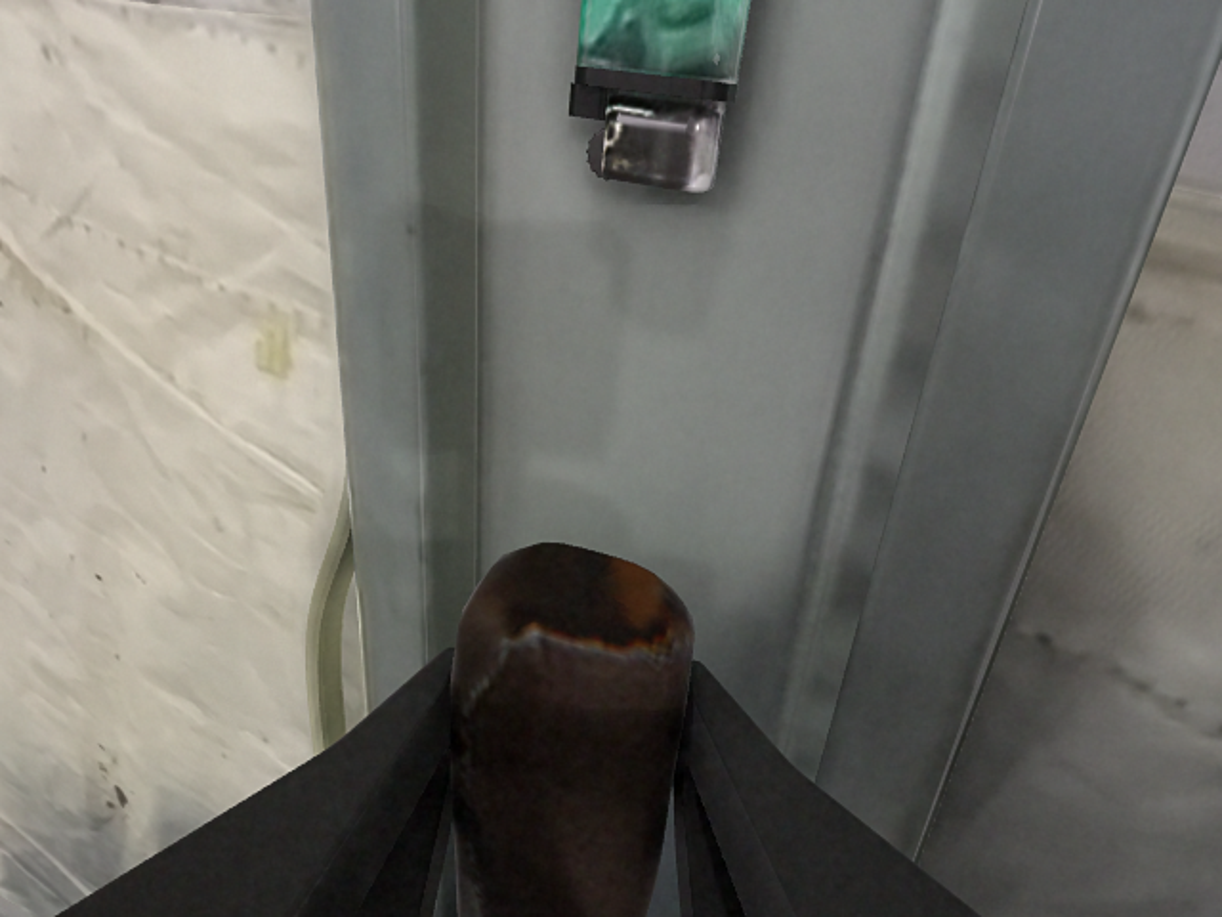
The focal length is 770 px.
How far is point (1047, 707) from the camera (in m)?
0.140
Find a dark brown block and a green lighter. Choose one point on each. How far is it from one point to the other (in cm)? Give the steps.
Dark brown block: pixel (568, 778), depth ≈ 9.6 cm
Green lighter: pixel (646, 111), depth ≈ 11.8 cm
Offset across the image ≈ 9.3 cm
Depth offset = 11.8 − 9.6 = 2.2 cm
Straight-line distance = √(offset across the image² + depth offset²) = √(9.3² + 2.2²) = 9.6 cm
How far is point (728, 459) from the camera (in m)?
0.146
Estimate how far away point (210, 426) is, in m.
0.213
